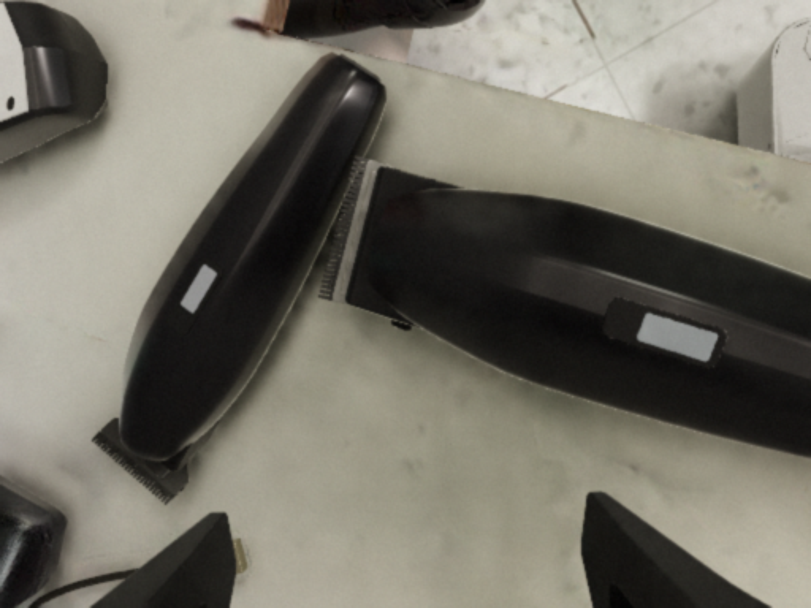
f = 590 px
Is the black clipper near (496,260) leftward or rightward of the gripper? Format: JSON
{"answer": "right"}

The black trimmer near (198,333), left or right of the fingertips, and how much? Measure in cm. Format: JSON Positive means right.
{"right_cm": -6.5}

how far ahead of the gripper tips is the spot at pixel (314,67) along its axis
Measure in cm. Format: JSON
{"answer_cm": 11.0}

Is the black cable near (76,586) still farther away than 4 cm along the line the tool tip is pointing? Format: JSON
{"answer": true}

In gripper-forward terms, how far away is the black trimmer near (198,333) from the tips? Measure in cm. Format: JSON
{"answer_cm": 8.3}

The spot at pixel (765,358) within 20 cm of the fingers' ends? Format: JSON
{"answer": true}

